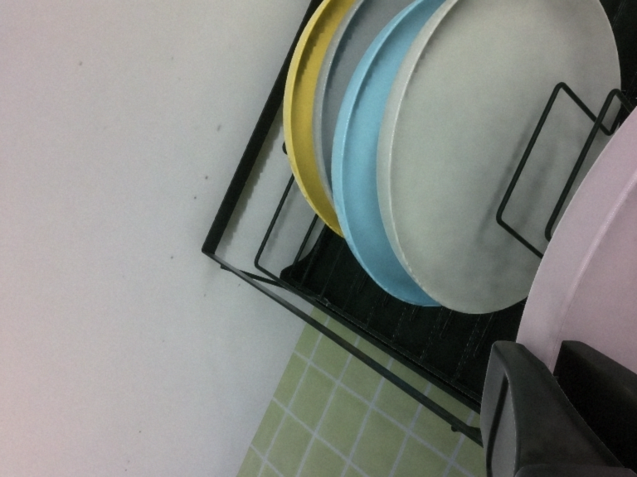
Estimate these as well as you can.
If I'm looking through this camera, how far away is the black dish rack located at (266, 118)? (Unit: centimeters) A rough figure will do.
approximately 44 centimeters

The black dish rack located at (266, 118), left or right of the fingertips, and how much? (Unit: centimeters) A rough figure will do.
left by 9 centimeters

